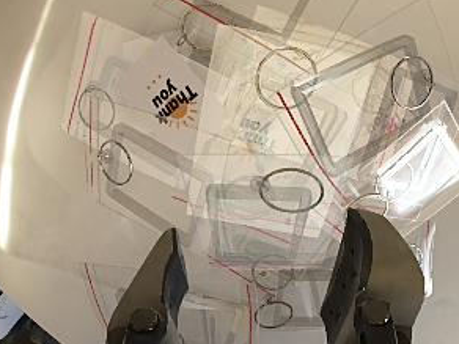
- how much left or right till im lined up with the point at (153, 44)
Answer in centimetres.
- Probably 4.8 centimetres left.
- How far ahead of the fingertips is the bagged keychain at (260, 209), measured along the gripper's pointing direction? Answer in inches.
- Roughly 0.5 inches.
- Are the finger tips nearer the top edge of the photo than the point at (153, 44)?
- No.
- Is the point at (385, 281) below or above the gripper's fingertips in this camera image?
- In the camera image, the point at (385, 281) is below the gripper's fingertips.
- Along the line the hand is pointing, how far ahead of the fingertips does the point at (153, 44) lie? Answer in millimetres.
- 52 millimetres in the pointing direction.
